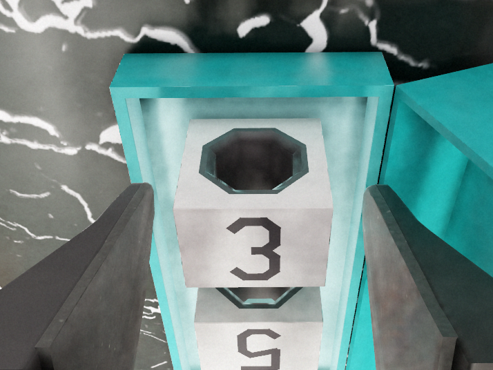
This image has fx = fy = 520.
Distance from the claw tips to the spot at pixel (362, 361) is estimated at 12.6 cm.
Along the gripper's pointing direction, the spot at pixel (68, 53) lies ahead of the fingertips by 2.9 cm.
Relative to where the jaws point in the wrist view, the spot at pixel (68, 53) is 5.0 cm up.
To grasp the spot at pixel (68, 53), the jaws have to slide left.
